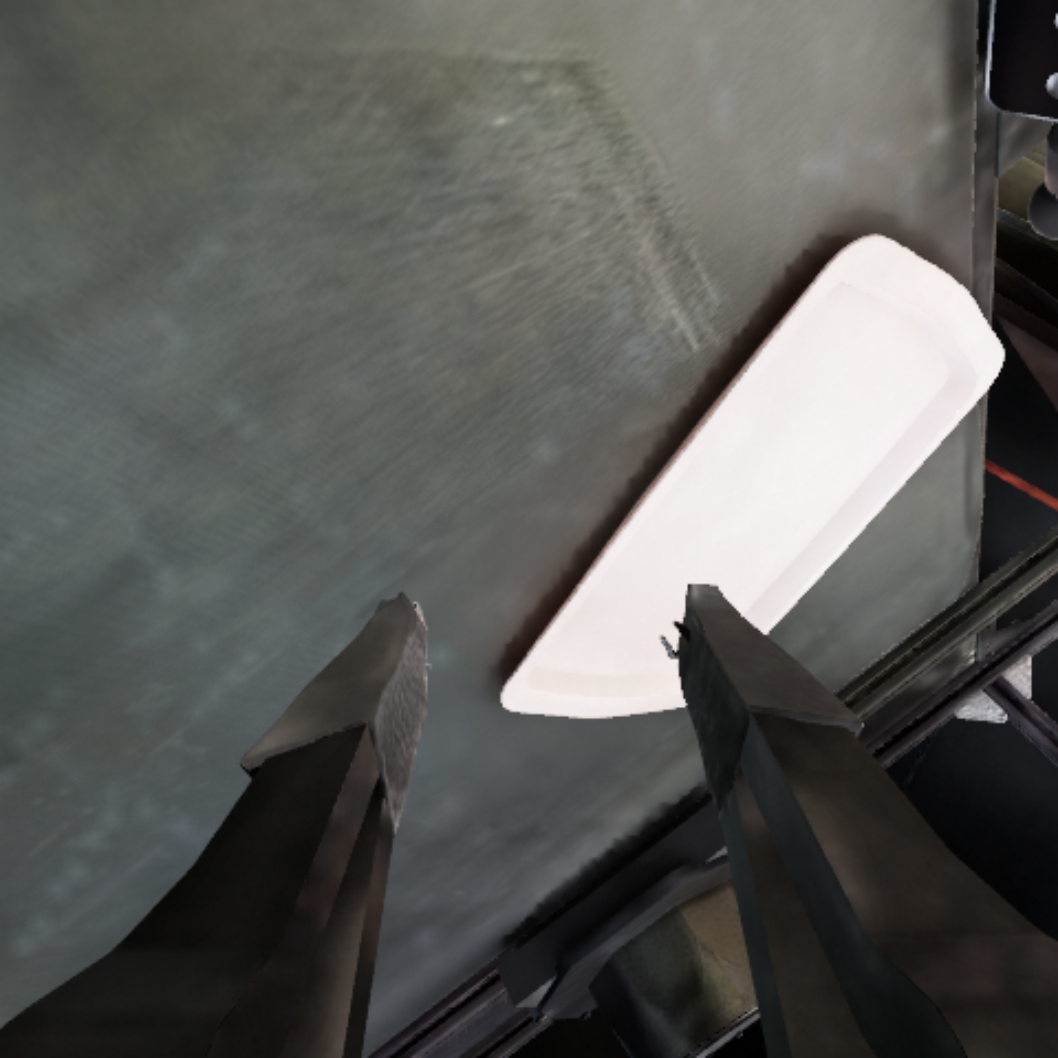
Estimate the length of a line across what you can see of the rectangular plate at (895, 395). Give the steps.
True size ≈ 22.4 cm
Opposite edges: (582, 718), (949, 275)
Size in the image = √((949 - 582)² + (718 - 275)²) = 575 px
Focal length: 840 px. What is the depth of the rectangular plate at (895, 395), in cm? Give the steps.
Distance = focal length × true size / size in the image = 840 × 22.4 / 575 = 32.7 cm
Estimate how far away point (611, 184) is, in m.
0.208
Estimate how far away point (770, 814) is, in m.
0.095
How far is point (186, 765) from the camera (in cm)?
27.7
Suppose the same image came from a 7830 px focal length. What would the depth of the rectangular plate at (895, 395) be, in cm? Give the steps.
Distance = focal length × true size / size in the image = 7830 × 22.4 / 575 = 305.0 cm
